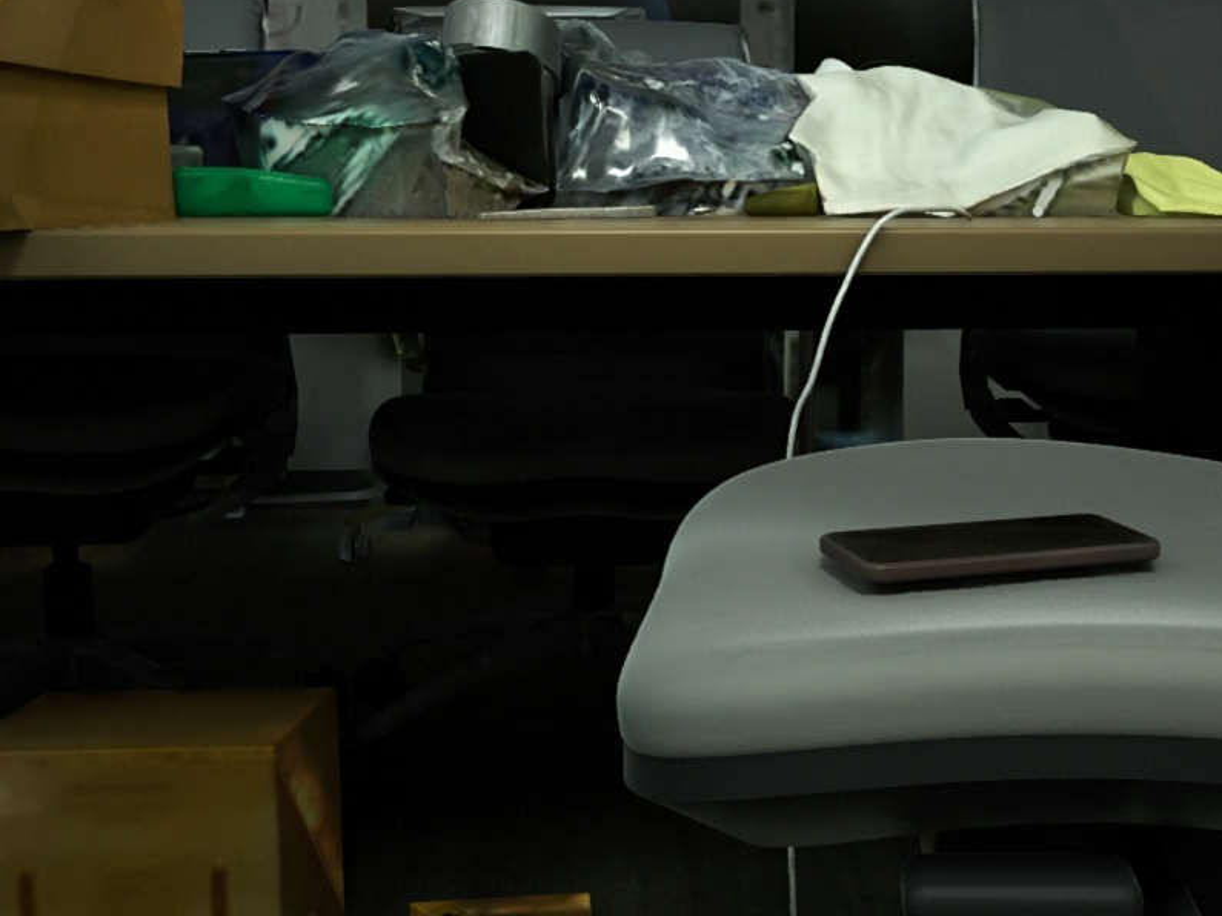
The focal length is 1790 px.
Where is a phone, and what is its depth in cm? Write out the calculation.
Position in the image: (987, 549)
Edge pixels: (831, 559), (1148, 536)
Size in pixels = √((1148 − 831)² + (559 − 536)²) = 318 px
Actual size ≈ 15.4 cm
Distance = focal length × actual size / size in pixels = 1790 × 15.4 / 318 = 86.7 cm
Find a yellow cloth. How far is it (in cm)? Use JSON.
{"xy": [1165, 188], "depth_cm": 133.9}
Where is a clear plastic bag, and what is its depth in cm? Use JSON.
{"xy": [615, 134], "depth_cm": 130.8}
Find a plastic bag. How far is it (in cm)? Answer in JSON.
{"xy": [415, 165], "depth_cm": 125.0}
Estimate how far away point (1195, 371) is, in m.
1.772
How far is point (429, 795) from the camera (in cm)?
210.3
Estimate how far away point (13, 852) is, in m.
1.497
